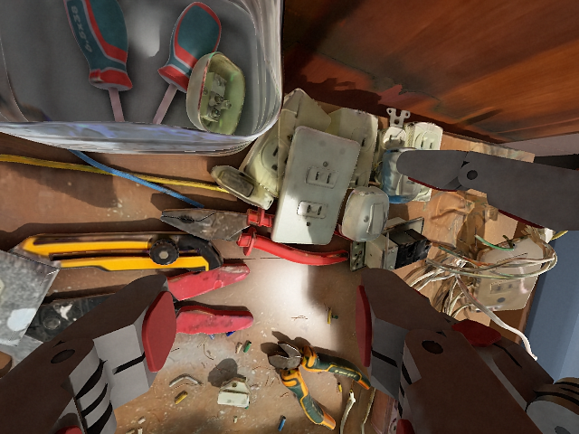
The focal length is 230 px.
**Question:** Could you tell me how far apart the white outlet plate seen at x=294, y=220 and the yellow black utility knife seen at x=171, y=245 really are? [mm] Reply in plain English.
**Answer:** The segment joining the white outlet plate seen at x=294, y=220 and the yellow black utility knife seen at x=171, y=245 has a length of 113 mm.

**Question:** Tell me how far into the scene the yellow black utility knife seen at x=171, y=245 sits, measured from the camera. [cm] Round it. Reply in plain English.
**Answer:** Along the camera's viewing axis, the yellow black utility knife seen at x=171, y=245 is 20 cm out.

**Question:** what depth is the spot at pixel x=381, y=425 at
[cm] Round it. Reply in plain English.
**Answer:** The spot at pixel x=381, y=425 appears at a camera distance of 34 cm.

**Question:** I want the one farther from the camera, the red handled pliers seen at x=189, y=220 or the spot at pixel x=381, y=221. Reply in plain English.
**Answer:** Of the red handled pliers seen at x=189, y=220 and the spot at pixel x=381, y=221, the one farther from the camera is the spot at pixel x=381, y=221.

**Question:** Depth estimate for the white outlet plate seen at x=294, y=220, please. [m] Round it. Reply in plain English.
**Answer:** Along the camera's viewing axis, the white outlet plate seen at x=294, y=220 is 0.23 m out.

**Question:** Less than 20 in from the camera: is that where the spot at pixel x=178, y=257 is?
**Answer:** yes

